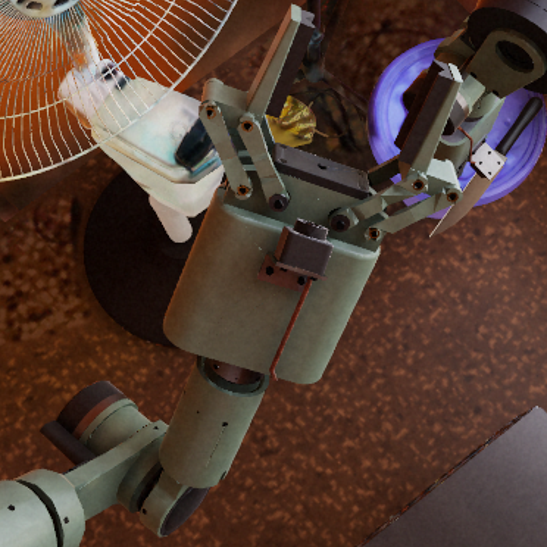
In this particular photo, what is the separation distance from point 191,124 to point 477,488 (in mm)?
464

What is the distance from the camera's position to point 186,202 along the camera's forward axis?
3.505 feet

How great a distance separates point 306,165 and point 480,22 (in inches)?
4.78

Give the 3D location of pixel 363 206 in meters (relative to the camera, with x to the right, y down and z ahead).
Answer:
(0.047, -0.035, 0.478)

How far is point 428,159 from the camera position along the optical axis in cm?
46.8

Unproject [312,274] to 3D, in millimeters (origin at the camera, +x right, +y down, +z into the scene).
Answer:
(19, 0, 456)

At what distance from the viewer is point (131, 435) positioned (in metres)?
0.615

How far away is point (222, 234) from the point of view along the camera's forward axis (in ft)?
1.596

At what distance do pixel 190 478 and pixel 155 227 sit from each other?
76.8 cm

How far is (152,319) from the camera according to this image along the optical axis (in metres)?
1.323

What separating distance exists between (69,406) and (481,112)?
51.0 centimetres

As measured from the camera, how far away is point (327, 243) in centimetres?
45.6

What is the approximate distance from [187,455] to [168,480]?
0.106 ft

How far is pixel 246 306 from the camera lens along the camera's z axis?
50.9 centimetres

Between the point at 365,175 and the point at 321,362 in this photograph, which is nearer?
the point at 365,175

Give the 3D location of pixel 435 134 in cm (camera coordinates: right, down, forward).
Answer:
(8.2, -7.0, 46.0)

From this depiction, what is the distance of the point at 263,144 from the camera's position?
1.508ft

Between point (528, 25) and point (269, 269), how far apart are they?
182 millimetres

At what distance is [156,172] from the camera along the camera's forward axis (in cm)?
94.9
